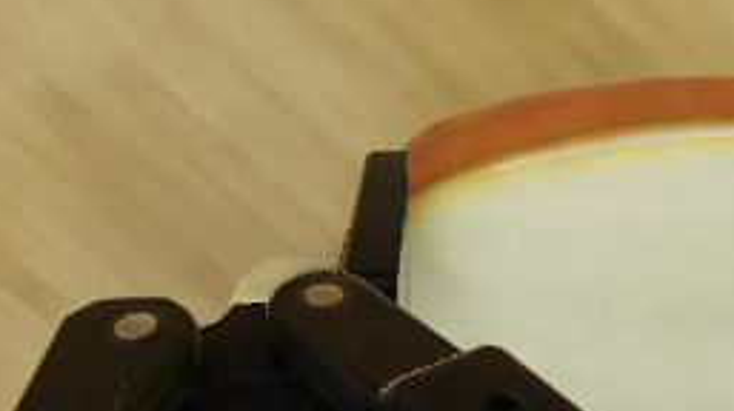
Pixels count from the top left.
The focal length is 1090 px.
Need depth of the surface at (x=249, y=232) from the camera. 23.6 cm.
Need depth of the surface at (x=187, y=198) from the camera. 23.4 cm.
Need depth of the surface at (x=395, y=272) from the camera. 12.3 cm.
